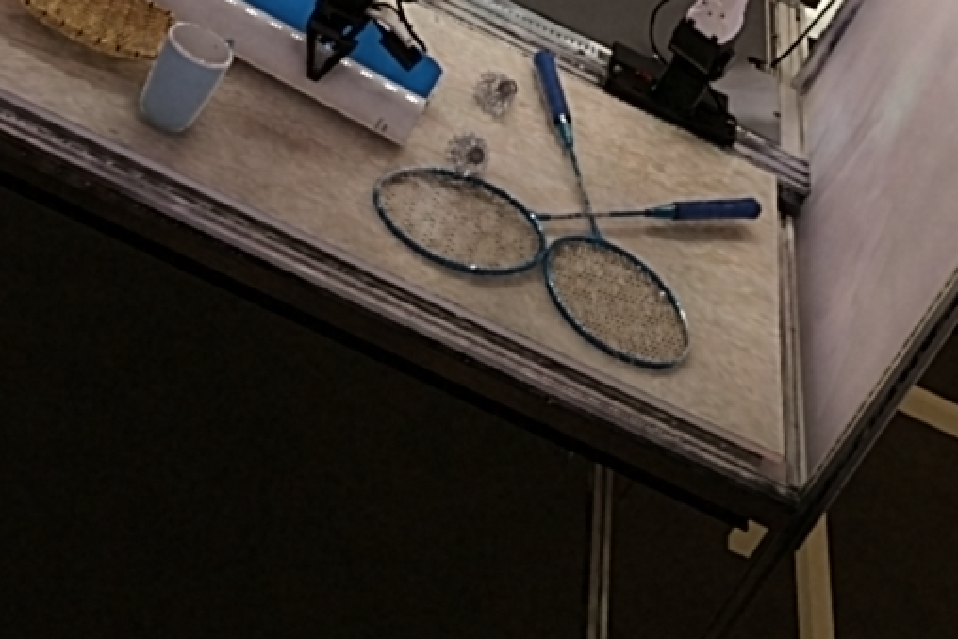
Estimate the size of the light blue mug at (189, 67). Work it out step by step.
True span ~ 13.1 cm
Edges: (159, 127), (208, 30)
Span in pixels = sqrt((208 - 159)**2 + (127 - 30)**2) = 109 px
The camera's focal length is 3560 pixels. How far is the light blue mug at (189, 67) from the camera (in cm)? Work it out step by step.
Distance = focal length * true span / span in pixels = 3560 * 13.1 / 109 = 427.9 cm
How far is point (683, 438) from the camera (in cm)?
428.3
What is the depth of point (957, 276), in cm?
411.2
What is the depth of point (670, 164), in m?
4.806
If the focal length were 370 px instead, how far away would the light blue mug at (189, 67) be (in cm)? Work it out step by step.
Distance = focal length * true span / span in pixels = 370 * 13.1 / 109 = 44.5 cm
